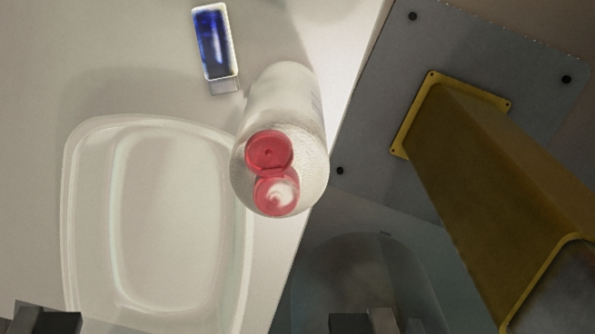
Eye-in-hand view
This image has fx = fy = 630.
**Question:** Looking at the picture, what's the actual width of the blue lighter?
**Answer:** 29 mm

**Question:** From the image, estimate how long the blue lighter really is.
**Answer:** 75 mm

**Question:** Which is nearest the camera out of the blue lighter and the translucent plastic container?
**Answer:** the blue lighter

